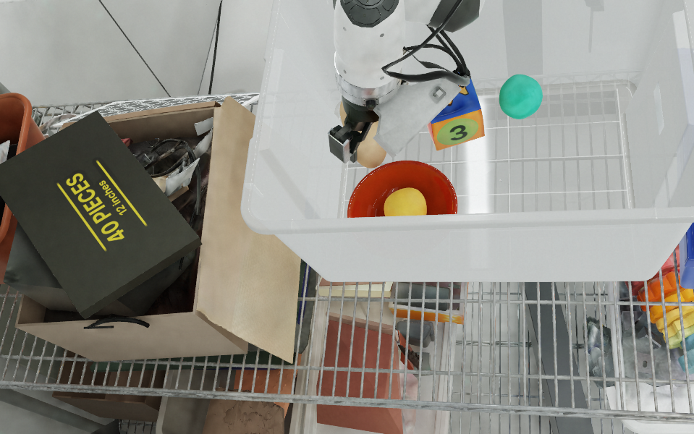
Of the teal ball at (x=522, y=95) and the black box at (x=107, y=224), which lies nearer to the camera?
The black box is closer.
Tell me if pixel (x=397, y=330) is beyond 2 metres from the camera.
Nope
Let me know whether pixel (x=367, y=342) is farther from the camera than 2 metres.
Nope
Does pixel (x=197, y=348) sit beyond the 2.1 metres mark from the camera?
Nope
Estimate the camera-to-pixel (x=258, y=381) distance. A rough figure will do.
Looks like 1.5 metres.
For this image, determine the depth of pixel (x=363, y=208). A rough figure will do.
I'd say 1.1 metres.
